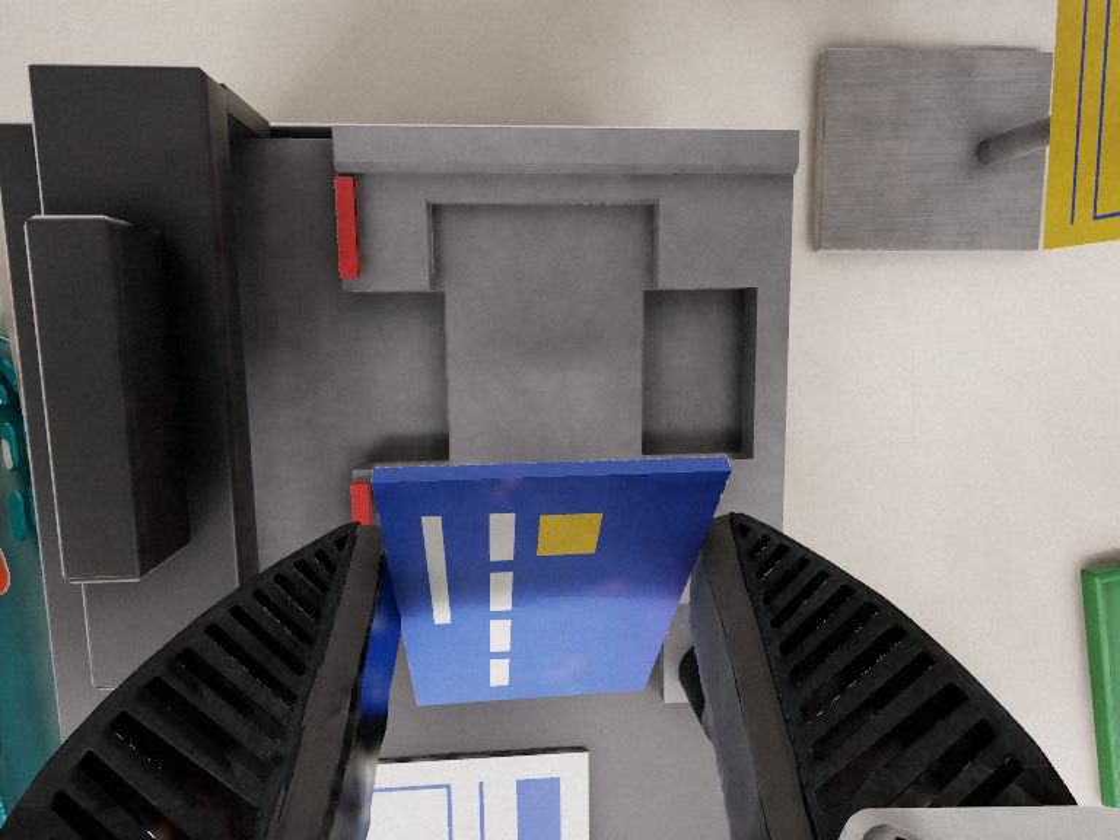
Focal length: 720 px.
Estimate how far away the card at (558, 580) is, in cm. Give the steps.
Actual size ≈ 5.4 cm
Edge pixels: (392, 586), (689, 577)
Size in the image = √((689 − 392)² + (586 − 577)²) = 297 px
Distance = focal length × actual size / size in the image = 720 × 5.4 / 297 = 13.1 cm
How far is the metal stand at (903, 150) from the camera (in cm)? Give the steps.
Actual size ≈ 11.1 cm
Edge pixels: (815, 149), (1045, 154)
Size in the image = √((1045 − 815)² + (154 − 149)²) = 230 px
Distance = focal length × actual size / size in the image = 720 × 11.1 / 230 = 34.7 cm
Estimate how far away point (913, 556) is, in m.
0.37
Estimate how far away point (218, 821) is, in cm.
8.6
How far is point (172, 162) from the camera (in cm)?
15.2
